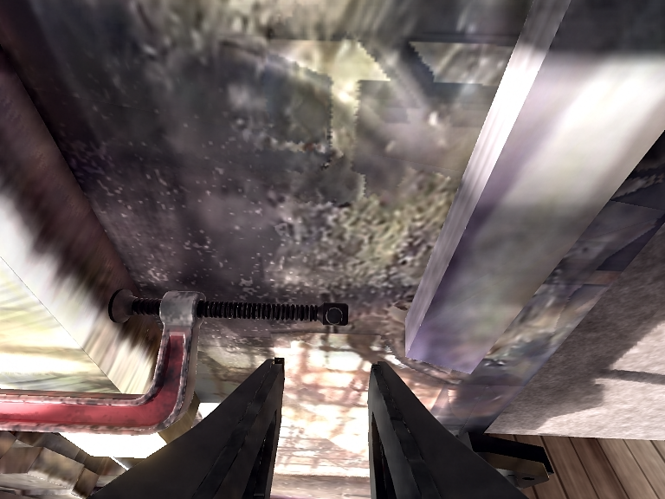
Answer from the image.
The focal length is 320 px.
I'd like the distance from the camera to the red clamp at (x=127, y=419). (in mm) It's about 153 mm away.
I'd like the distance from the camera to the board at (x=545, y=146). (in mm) It's about 97 mm away.
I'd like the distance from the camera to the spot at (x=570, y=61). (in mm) It's about 82 mm away.
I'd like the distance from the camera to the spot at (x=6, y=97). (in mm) It's about 107 mm away.
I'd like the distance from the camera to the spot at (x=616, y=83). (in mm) It's about 86 mm away.
